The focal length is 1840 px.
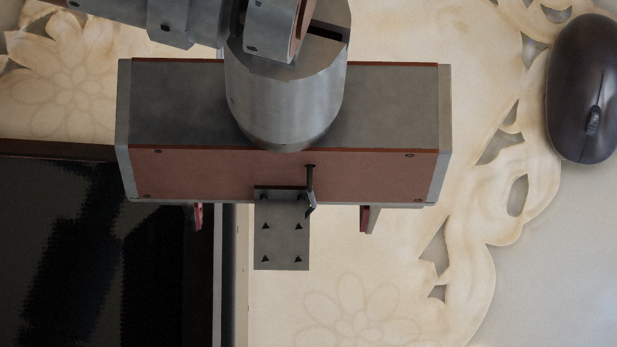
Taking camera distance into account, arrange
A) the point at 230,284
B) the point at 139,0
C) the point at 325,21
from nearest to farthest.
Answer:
the point at 139,0, the point at 325,21, the point at 230,284

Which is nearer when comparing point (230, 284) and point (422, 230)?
point (230, 284)

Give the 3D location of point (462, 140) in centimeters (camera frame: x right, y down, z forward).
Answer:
(11.2, -2.4, 133.6)

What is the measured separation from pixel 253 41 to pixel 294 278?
1.994 feet

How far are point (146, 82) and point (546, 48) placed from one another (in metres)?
0.59

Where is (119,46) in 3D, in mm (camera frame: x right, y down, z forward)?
(-134, -90, 1303)

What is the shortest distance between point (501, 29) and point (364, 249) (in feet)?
0.67

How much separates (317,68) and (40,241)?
55.2cm

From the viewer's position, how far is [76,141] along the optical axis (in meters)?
1.27

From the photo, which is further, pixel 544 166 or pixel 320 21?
pixel 544 166

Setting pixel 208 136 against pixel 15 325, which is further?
pixel 15 325

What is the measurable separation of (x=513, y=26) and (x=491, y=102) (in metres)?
0.06

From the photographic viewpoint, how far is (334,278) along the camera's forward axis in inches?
50.57

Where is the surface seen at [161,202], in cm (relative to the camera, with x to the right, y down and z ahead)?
(-7.3, 1.4, 91.2)

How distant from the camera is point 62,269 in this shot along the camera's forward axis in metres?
1.24

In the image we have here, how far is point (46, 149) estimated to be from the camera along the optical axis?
1.26 metres

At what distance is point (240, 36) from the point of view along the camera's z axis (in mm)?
734

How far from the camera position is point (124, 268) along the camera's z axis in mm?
1249

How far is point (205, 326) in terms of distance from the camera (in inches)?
49.10

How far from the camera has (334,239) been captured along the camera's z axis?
50.92 inches

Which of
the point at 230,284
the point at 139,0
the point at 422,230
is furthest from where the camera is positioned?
the point at 422,230

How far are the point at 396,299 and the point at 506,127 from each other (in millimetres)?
157

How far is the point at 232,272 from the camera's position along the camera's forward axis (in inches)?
40.47
